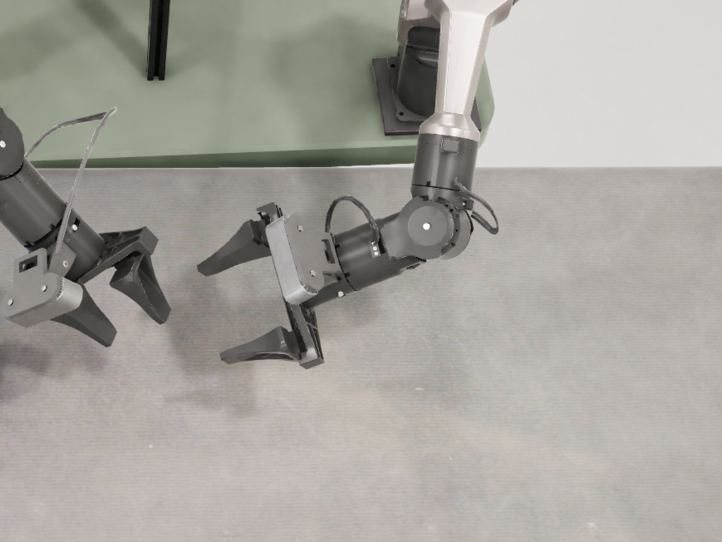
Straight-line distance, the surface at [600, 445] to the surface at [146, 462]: 0.47 metres.
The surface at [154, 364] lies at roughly 2.00 metres from the camera.
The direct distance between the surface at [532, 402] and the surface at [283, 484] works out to 0.28 metres.
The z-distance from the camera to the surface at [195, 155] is 2.16 metres.
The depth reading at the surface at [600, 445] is 2.02 metres.
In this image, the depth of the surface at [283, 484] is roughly 1.95 metres.
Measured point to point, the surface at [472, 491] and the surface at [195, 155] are 0.50 metres apart.
